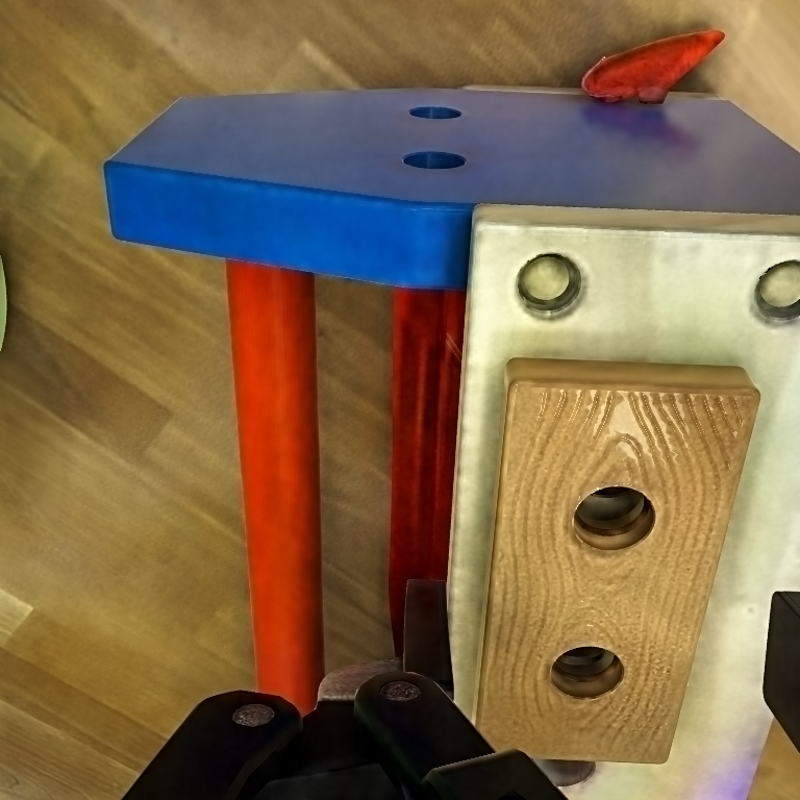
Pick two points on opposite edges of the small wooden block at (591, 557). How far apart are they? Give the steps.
True size ≈ 4.1 cm
Edge pixels: (487, 548), (716, 569)
Size in the image = sqrt((716 - 487)^2 + (569 - 548)^2) = 230 px
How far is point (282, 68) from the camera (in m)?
0.25
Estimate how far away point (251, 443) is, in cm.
22.4
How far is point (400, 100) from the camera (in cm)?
22.1
